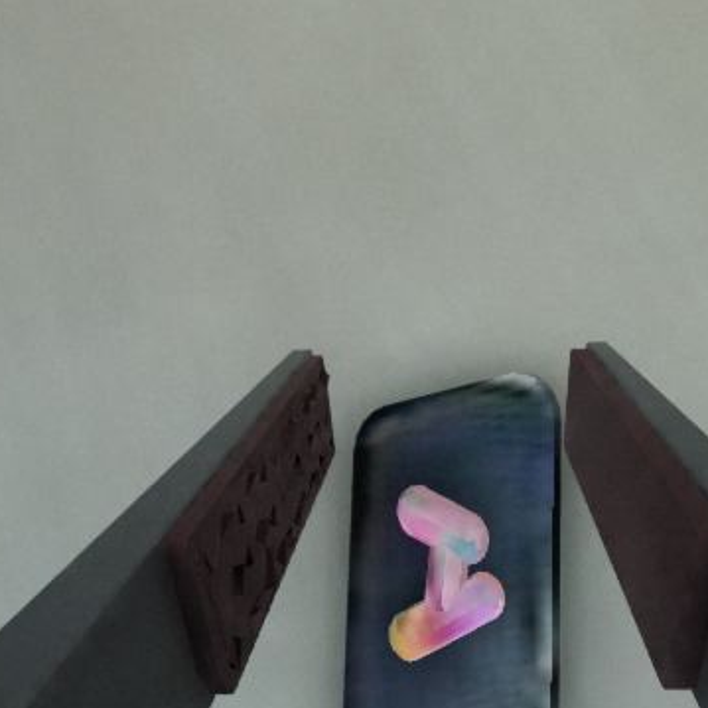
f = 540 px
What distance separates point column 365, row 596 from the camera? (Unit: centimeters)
13 cm.
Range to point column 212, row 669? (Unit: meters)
0.05 m.
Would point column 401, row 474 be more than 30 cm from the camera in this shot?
No.
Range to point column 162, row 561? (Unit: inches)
2 in.
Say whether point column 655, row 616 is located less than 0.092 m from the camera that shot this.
Yes.
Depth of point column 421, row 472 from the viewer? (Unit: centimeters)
14 cm.
